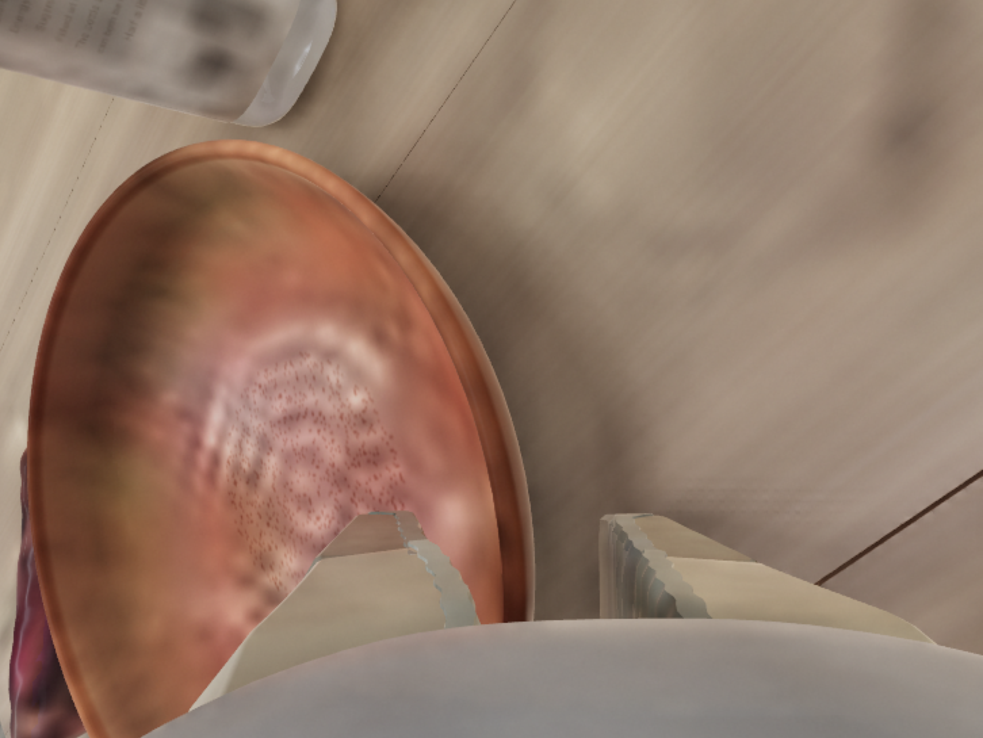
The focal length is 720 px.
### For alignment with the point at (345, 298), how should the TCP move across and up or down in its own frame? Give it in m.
left by 0.046 meters and up by 0.062 meters

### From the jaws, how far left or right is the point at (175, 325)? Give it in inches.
left by 4.5 inches

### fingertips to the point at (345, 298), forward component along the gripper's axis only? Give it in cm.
5.7 centimeters

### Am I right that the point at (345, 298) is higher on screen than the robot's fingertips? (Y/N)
Y

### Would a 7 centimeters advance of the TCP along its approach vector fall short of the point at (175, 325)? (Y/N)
Y

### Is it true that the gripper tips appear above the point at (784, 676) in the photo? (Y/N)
Y

